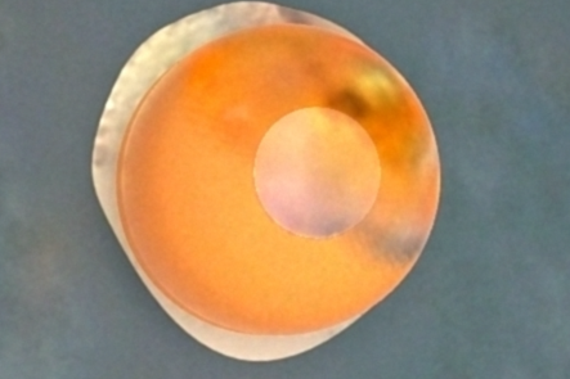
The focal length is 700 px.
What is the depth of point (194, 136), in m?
0.122
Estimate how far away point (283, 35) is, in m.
0.128
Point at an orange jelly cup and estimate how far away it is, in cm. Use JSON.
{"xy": [221, 109], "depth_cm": 12.1}
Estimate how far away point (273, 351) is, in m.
0.176
